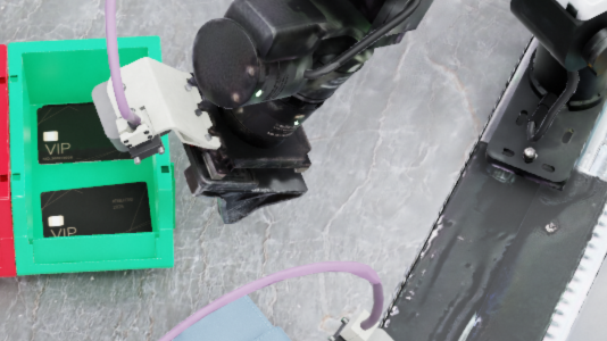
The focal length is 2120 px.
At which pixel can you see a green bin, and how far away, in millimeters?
(59,69), 1690 millimeters

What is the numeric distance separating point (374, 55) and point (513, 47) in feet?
0.383

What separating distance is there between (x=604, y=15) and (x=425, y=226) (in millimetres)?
224

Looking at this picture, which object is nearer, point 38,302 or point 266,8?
point 266,8

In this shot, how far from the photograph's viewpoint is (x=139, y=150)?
1.379 metres

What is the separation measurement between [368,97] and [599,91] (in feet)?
0.618

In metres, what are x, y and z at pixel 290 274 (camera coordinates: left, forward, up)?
(0.008, 1.258, -0.062)

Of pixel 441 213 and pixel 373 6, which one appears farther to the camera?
pixel 441 213

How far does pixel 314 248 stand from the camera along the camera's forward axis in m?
1.673

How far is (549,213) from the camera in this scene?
1.690 m

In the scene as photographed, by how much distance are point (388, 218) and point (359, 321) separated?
0.335 m

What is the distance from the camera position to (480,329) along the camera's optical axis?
1.636m

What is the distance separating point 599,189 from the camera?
1703mm

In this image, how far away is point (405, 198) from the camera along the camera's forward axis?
5.572ft

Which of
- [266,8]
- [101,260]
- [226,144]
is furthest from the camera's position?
[101,260]

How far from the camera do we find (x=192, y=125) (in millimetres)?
1401

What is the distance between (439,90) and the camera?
5.748 feet

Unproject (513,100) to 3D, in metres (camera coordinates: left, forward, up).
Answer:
(-0.170, 1.716, 0.057)
